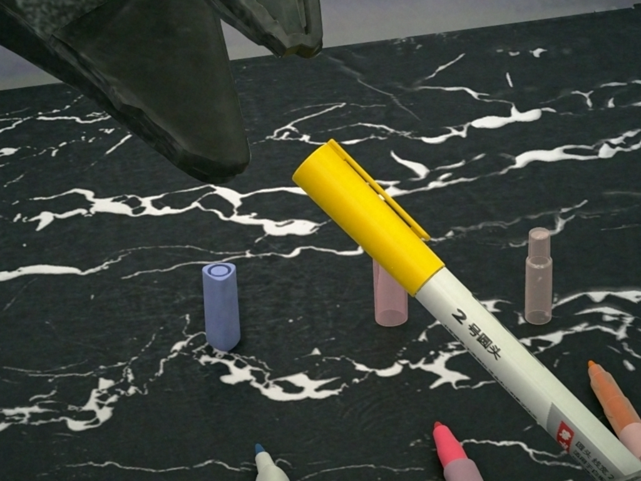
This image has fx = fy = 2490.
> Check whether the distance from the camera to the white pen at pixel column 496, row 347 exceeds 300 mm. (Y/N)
Y
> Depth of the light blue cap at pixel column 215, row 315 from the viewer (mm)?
881
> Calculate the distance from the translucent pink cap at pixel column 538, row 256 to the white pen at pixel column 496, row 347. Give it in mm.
307
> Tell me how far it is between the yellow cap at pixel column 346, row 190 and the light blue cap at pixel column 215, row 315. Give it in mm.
303
